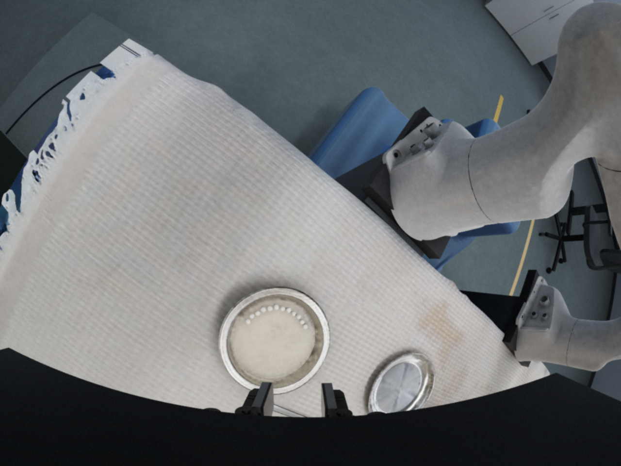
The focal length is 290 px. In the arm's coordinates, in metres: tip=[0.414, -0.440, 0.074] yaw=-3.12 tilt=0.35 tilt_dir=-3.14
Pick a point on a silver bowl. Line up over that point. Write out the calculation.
Silver bowl: at (250, 346)
Where the gripper would land: (253, 331)
Error right in the picture ≈ -0.005 m
Error up in the picture ≈ -0.019 m
Picture right, in the arm's axes = (cos(yaw), sin(yaw)) = (cos(-3.12), sin(-3.12)) = (-1.000, -0.022)
Picture up, in the arm's axes = (-sin(yaw), cos(yaw)) = (0.022, -1.000)
Move = error right * picture right + error up * picture up = -0.005 * (-1.000, -0.022) + (-0.019) * (0.022, -1.000) = (0.005, 0.019) m
Goal = tip + move = (0.414, -0.440) + (0.005, 0.019) = (0.419, -0.421) m
Distance to move = sqrt(0.005^2 + 0.019^2) = 0.01965 m
Already lined up (within 0.02 m)? 0.01965 < 0.02, so yes
